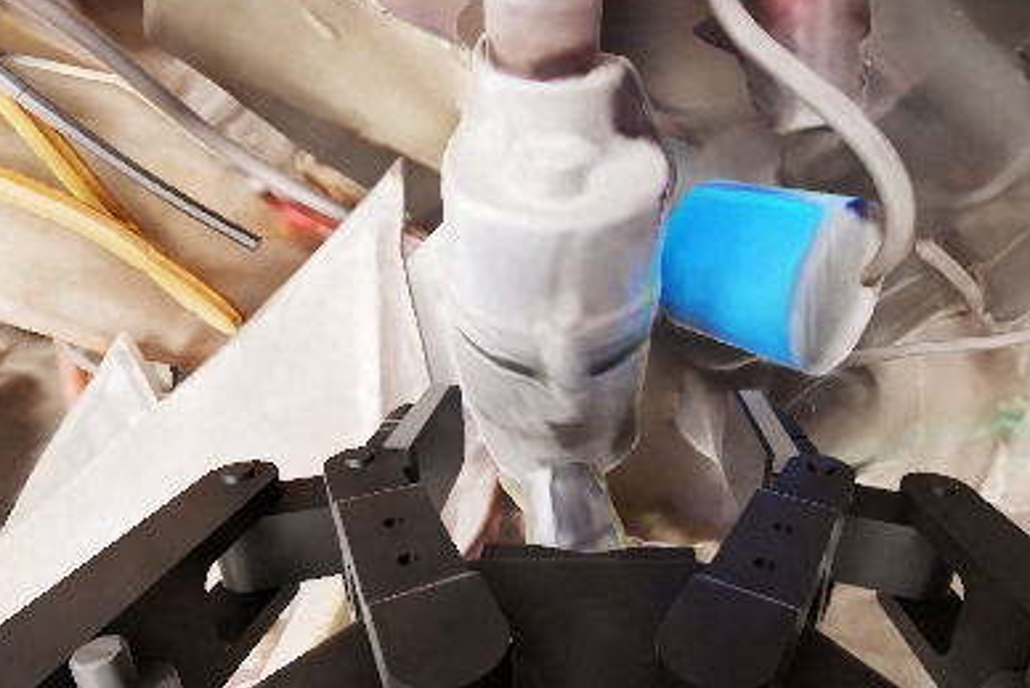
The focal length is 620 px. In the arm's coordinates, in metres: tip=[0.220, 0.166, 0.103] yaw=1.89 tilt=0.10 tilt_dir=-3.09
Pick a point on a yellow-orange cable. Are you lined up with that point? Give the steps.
Yellow-orange cable: pixel (110, 229)
Where the gripper would land: (593, 396)
Gap right in the image ~ -0.141 m
Gap up in the image ~ 0.043 m
Image right, in the arm's axes = (cos(yaw), sin(yaw)) = (cos(1.89), sin(1.89)) = (-0.314, 0.949)
Image up, in the arm's axes = (-sin(yaw), cos(yaw)) = (-0.949, -0.314)
Move = gap right * image right + gap up * image up = -0.141 * (-0.314, 0.949) + 0.043 * (-0.949, -0.314) = (0.003, -0.147) m
New position = tip + move = (0.220, 0.166) + (0.003, -0.147) = (0.223, 0.019) m
Length of the move = sqrt(0.003**2 + (-0.147)**2) = 0.147 m
Lined up (within 0.02 m)? 0.147 >= 0.02, so no
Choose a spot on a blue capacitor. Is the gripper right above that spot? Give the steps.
Blue capacitor: pixel (781, 304)
Where the gripper would land: (593, 396)
Gap right in the image ~ 0.051 m
Gap up in the image ~ 0.027 m
Image right, in the arm's axes = (cos(yaw), sin(yaw)) = (cos(1.89), sin(1.89)) = (-0.314, 0.949)
Image up, in the arm's axes = (-sin(yaw), cos(yaw)) = (-0.949, -0.314)
Move = gap right * image right + gap up * image up = 0.051 * (-0.314, 0.949) + 0.027 * (-0.949, -0.314) = (-0.042, 0.040) m
New position = tip + move = (0.220, 0.166) + (-0.042, 0.040) = (0.178, 0.206) m
Length of the move = sqrt((-0.042)**2 + 0.040**2) = 0.058 m
Lined up (within 0.02 m)? 0.058 >= 0.02, so no
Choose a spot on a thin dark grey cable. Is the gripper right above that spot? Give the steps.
Thin dark grey cable: pixel (46, 110)
Where the gripper would land: (593, 396)
Gap right in the image ~ -0.147 m
Gap up in the image ~ 0.074 m
Image right, in the arm's axes = (cos(yaw), sin(yaw)) = (cos(1.89), sin(1.89)) = (-0.314, 0.949)
Image up, in the arm's axes = (-sin(yaw), cos(yaw)) = (-0.949, -0.314)
Move = gap right * image right + gap up * image up = -0.147 * (-0.314, 0.949) + 0.074 * (-0.949, -0.314) = (-0.024, -0.163) m
New position = tip + move = (0.220, 0.166) + (-0.024, -0.163) = (0.196, 0.003) m
Length of the move = sqrt((-0.024)**2 + (-0.163)**2) = 0.165 m
Lined up (within 0.02 m)? 0.165 >= 0.02, so no
